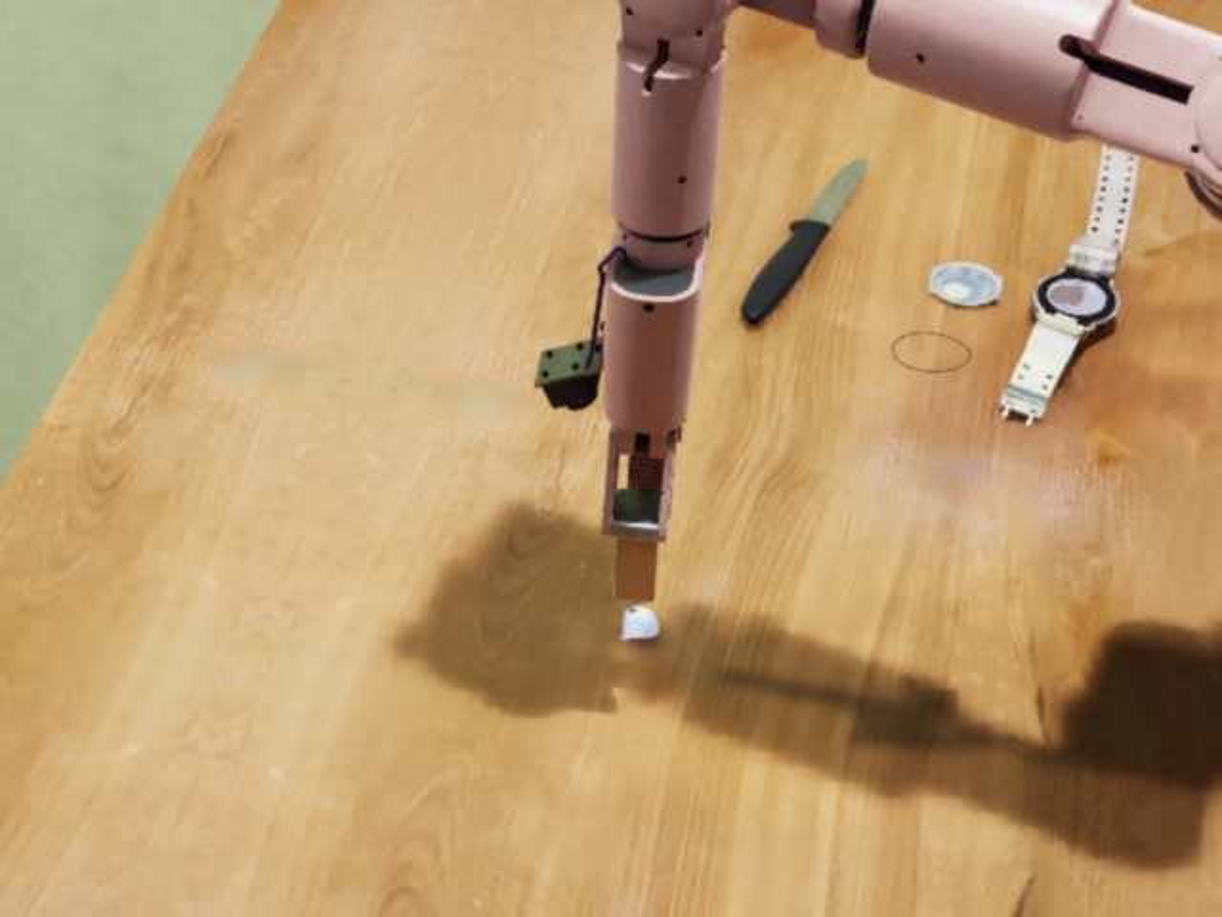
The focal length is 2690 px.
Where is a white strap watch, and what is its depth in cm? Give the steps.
Location: (1070, 318)
Opposite edges: (1046, 275), (1118, 310)
Apparent size = √((1118 − 1046)² + (310 − 275)²) = 80 px
True size ≈ 5.0 cm
Depth = focal length × true size ÷ apparent size = 2690 × 5.0 ÷ 80 = 168.1 cm
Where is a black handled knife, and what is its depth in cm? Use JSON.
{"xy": [758, 302], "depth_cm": 160.8}
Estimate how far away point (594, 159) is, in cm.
174.3
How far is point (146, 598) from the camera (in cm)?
141.2
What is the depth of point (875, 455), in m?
1.522
